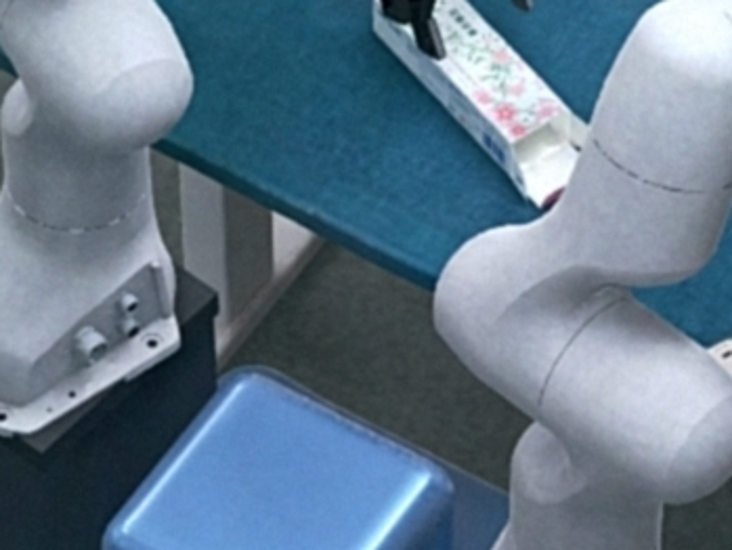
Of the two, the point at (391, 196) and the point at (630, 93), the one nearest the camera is the point at (630, 93).
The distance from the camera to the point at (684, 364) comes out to 13.1 feet.
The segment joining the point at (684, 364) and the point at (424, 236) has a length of 2.0 feet.
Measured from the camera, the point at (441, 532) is 14.5 feet away.
